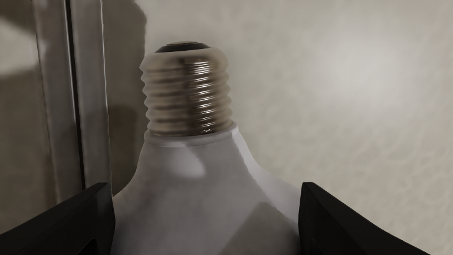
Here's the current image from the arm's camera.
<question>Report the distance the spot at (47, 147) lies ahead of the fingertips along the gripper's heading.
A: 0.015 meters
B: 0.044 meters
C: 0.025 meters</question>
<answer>B</answer>
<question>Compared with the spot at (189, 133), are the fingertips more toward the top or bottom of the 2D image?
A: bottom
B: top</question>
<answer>A</answer>
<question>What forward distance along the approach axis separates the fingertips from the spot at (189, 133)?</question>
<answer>0.012 meters.</answer>
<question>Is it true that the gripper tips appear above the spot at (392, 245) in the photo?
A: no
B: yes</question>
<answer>B</answer>
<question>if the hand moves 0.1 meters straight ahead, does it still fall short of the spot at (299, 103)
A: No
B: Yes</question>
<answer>A</answer>
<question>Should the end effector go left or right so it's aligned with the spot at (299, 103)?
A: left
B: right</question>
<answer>B</answer>
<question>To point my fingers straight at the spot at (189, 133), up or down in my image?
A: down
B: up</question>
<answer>B</answer>
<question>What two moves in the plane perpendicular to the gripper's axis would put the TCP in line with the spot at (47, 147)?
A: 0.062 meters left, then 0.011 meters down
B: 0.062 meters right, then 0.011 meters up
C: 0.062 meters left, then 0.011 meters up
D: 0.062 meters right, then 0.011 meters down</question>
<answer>A</answer>
